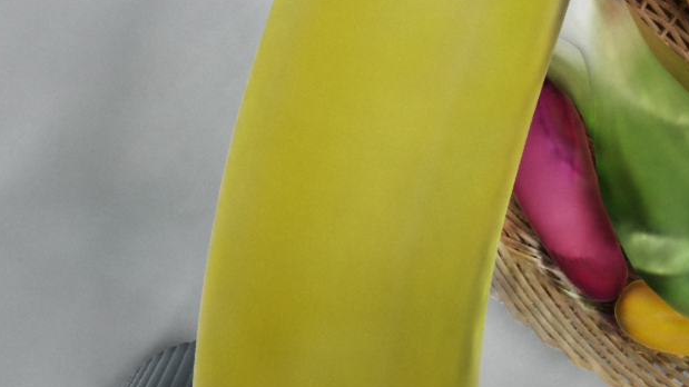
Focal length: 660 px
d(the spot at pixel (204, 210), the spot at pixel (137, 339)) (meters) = 0.072
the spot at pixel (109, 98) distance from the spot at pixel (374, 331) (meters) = 0.282
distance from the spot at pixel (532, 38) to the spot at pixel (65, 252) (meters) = 0.297
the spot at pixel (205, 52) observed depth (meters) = 0.316
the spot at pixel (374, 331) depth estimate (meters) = 0.063
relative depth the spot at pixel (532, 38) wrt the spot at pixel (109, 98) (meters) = -0.246
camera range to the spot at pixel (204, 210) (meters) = 0.322
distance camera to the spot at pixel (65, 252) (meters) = 0.318
